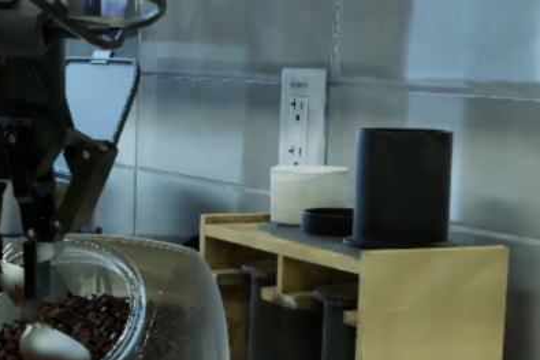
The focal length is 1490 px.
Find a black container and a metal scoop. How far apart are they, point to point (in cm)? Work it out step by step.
Black container: pixel (398, 159), depth ≈ 102.2 cm
Metal scoop: pixel (48, 352), depth ≈ 97.1 cm
Offset across the image ≈ 26.4 cm
Depth offset = 102.2 − 97.1 = 5.1 cm
Straight-line distance = √(offset across the image² + depth offset²) = √(26.4² + 5.1²) = 26.9 cm
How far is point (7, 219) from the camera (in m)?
1.266
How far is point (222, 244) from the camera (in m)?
1.205
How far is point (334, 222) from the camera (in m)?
1.102
